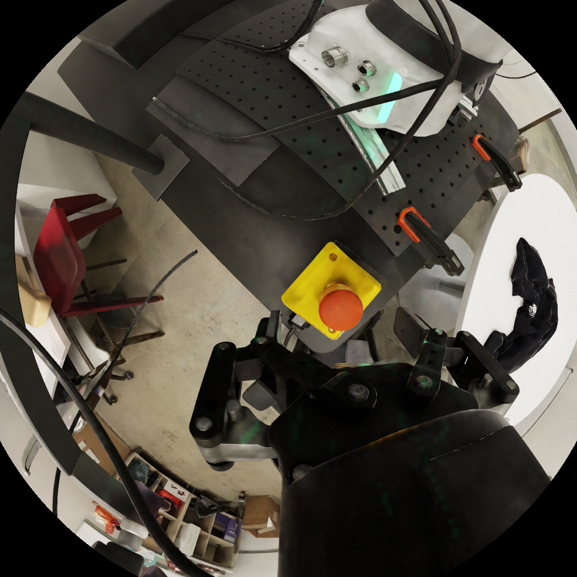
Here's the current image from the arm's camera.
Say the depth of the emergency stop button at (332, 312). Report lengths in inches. 6.9
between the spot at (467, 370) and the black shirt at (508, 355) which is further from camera black shirt at (508, 355)
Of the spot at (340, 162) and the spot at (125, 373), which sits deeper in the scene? spot at (125, 373)
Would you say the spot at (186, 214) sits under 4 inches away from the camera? No.
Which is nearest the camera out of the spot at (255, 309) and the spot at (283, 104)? spot at (283, 104)
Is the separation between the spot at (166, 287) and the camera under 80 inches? Yes.
